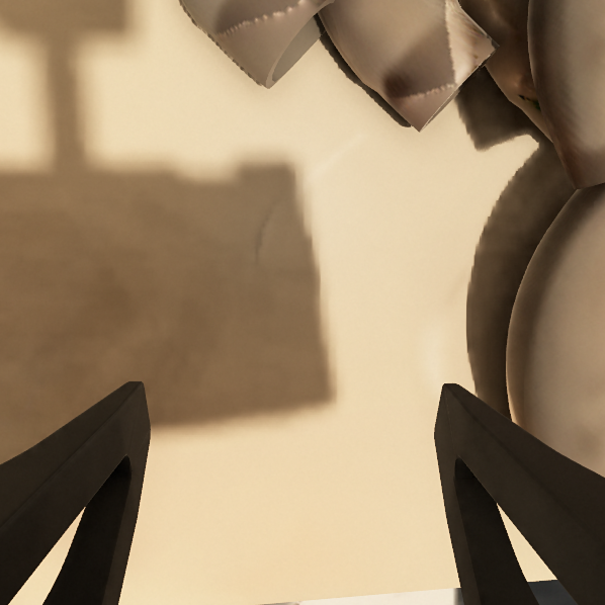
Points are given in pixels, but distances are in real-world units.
Input: If I drew a straight line from the point at (209,109) to the point at (258,424), how long would it be? Reply in plain English.
Output: The 3D distance between the point at (209,109) and the point at (258,424) comes to 10.2 cm.
Input: If I drew a straight line from the point at (203,125) to the point at (14,338), how long would it be? Reply in plain English.
Output: The 3D distance between the point at (203,125) and the point at (14,338) comes to 8.8 cm.
Input: If I drew a straight line from the point at (537,89) to the point at (73,401), how long would it be? Reply in plain English.
Output: The 3D distance between the point at (537,89) and the point at (73,401) comes to 15.9 cm.
Input: Is the point at (73,401) less than 40 cm away from where the picture was taken? Return a boolean.
Output: true
Input: Report the depth value at the point at (258,424). Reply in plain English.
Output: The camera's distance to the point at (258,424) comes out to 18.2 cm.
Input: How far is the point at (14,338) from where the picture was taken? Reply in plain English.
Output: Seen from the camera, the point at (14,338) lies at a depth of 17.2 cm.
Input: closest to cam between the point at (537,89) and the point at (203,125)? Reply in plain English.
Output: Between the point at (537,89) and the point at (203,125), the one that comes first in depth is the point at (537,89).
Input: Camera-to-point at (209,109) range? Reply in plain English.
Output: The range from the camera to the point at (209,109) is 18.8 cm.
